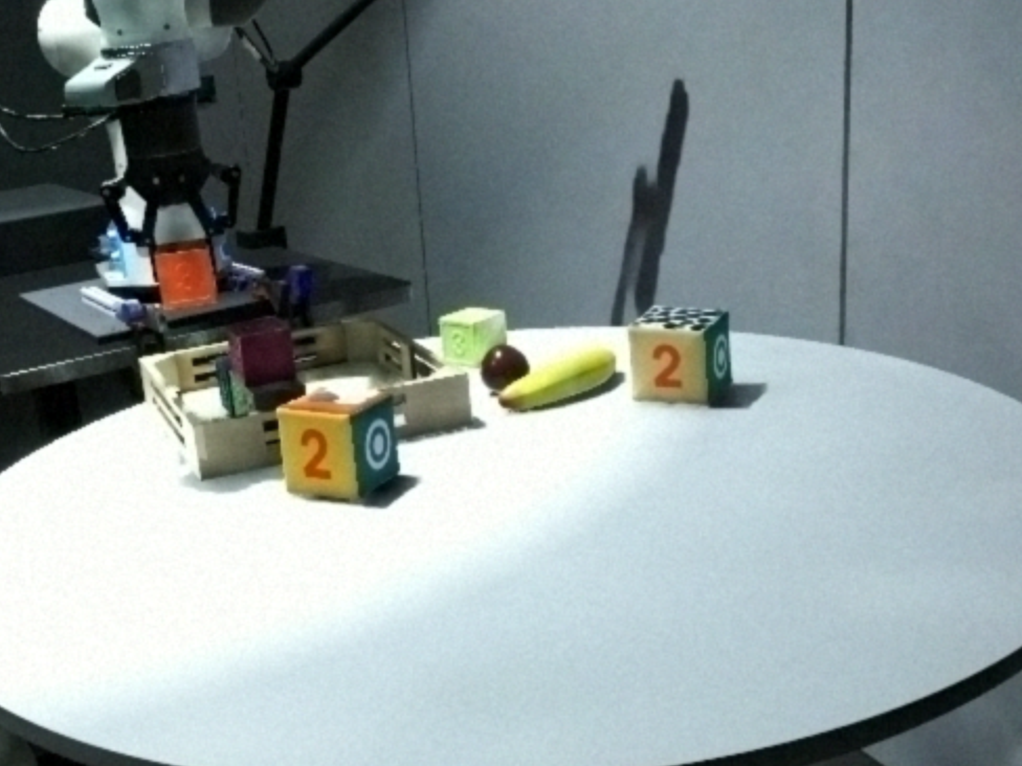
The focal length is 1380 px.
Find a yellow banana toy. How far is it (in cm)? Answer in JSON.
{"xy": [593, 373], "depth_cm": 141.9}
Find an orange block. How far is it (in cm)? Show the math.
Position in the image: (174, 260)
Edge pixels: (181, 240), (190, 305)
Span in the image = √((190 − 181)² + (305 − 240)²) = 66 px
Actual span ≈ 6.5 cm
Depth = focal length × actual span / span in the image = 1380 × 6.5 / 66 = 135.9 cm
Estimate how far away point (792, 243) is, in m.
1.961
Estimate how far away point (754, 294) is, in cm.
207.0
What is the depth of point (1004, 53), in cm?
153.7
